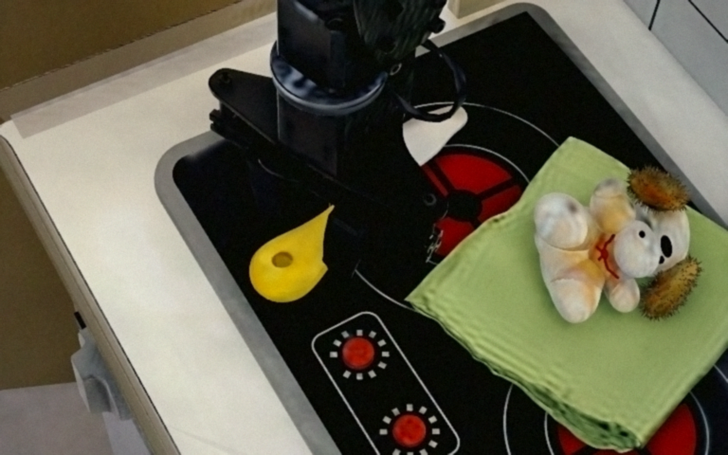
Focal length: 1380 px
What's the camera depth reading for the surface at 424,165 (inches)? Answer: Around 22.6 in
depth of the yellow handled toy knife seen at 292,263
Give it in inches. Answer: Around 20.8 in
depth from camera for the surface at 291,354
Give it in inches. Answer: Around 20.6 in
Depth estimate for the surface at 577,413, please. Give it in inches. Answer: Around 20.0 in
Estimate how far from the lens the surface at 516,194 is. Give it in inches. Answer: Around 22.4 in
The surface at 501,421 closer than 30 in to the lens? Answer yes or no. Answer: Yes
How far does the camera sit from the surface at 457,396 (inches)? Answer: Around 20.3 in
